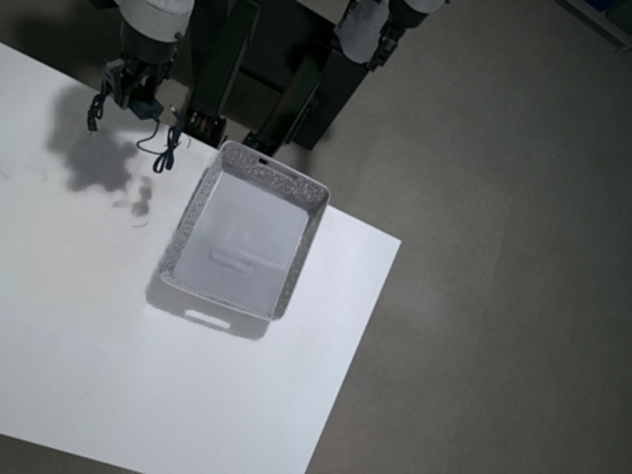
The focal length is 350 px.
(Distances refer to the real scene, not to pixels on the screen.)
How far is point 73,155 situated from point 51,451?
1.217 metres

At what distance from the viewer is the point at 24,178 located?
0.788m

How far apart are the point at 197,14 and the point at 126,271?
0.942 meters

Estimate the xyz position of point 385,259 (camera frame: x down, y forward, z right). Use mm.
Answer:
(67, 1023, 205)

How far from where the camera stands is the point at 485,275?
2041 millimetres

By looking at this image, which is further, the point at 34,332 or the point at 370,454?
the point at 370,454

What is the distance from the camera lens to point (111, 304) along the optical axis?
802 millimetres

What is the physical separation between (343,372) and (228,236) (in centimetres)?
47.5

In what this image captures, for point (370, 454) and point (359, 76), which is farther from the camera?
point (370, 454)

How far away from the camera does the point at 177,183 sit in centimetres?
88.4

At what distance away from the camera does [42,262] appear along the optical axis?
0.775 m

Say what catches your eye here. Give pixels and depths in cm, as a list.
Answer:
- gray container [245, 220]: 91.7 cm
- black power cord [139, 96]: 61.1 cm

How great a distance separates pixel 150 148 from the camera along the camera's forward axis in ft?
2.878

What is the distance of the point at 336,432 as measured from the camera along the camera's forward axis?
5.434 feet

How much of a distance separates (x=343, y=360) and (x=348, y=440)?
97.2cm

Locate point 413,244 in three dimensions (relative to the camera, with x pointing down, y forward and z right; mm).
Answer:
(43, 1931, 541)

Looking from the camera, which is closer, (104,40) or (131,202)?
(131,202)

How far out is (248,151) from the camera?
0.827m
